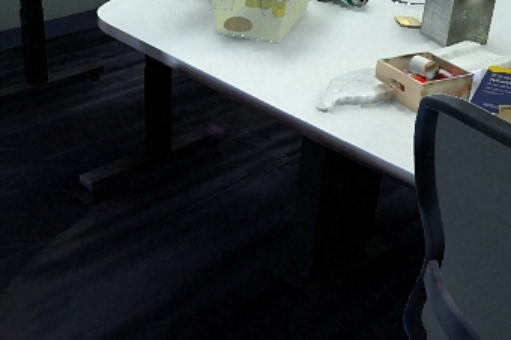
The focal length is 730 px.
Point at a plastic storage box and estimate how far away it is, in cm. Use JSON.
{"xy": [272, 17], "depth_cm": 165.7}
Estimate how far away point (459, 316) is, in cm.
88.7
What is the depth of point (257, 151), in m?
2.761
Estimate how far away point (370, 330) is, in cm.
190.5
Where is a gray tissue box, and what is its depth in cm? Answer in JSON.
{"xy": [459, 9], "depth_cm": 166.2}
